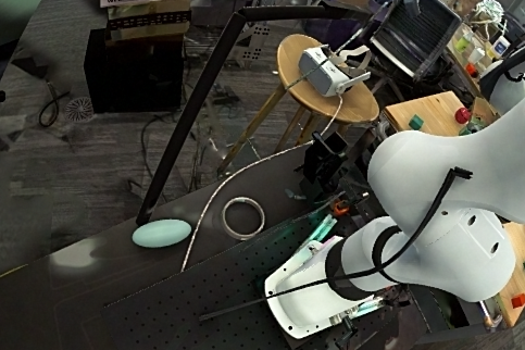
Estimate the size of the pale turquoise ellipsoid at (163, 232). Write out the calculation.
Real span ≈ 12.1 cm
Endpoints: (132, 238), (191, 228)
Span in the image = sqrt((191 - 132)^2 + (238 - 228)^2) = 60 px
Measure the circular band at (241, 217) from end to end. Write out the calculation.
Real span ≈ 9.8 cm
Endpoints: (227, 203), (258, 234)
Span in the image = sqrt((258 - 227)^2 + (234 - 203)^2) = 44 px
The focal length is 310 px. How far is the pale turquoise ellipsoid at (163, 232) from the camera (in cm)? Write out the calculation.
Depth = focal length * real span / span in the image = 310 * 12.1 / 60 = 62.5 cm
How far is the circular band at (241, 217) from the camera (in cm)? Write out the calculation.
Depth = focal length * real span / span in the image = 310 * 9.8 / 44 = 69.0 cm
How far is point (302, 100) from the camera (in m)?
0.877
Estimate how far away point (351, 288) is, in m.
0.480
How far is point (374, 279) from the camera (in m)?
0.431
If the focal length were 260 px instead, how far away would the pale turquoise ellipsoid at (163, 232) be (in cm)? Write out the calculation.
Depth = focal length * real span / span in the image = 260 * 12.1 / 60 = 52.4 cm
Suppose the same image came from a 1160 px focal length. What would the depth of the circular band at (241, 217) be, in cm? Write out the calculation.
Depth = focal length * real span / span in the image = 1160 * 9.8 / 44 = 258.4 cm
